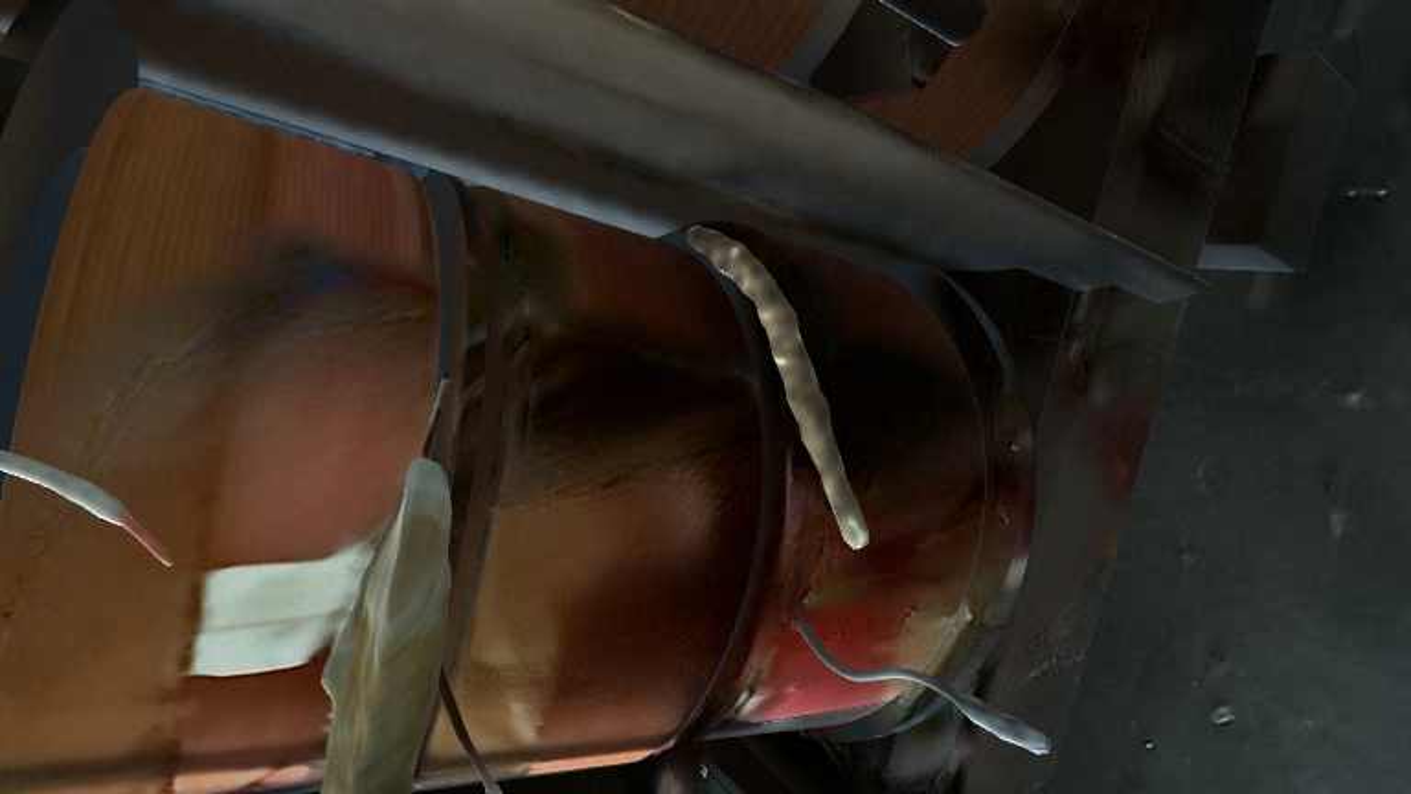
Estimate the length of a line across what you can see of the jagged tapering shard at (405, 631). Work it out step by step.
Real size ≈ 2.1 cm
Edges: (347, 620), (446, 640)
Size in the image = √((446 − 347)² + (640 − 620)²) = 101 px
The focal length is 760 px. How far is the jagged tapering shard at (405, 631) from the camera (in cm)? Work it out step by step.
Distance = focal length × real size ÷ size in the image = 760 × 2.1 ÷ 101 = 15.8 cm
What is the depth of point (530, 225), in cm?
24.2
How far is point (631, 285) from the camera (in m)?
0.246
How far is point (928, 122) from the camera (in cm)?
30.3
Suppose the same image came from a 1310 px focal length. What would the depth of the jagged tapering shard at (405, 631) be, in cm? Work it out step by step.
Distance = focal length × real size ÷ size in the image = 1310 × 2.1 ÷ 101 = 27.2 cm
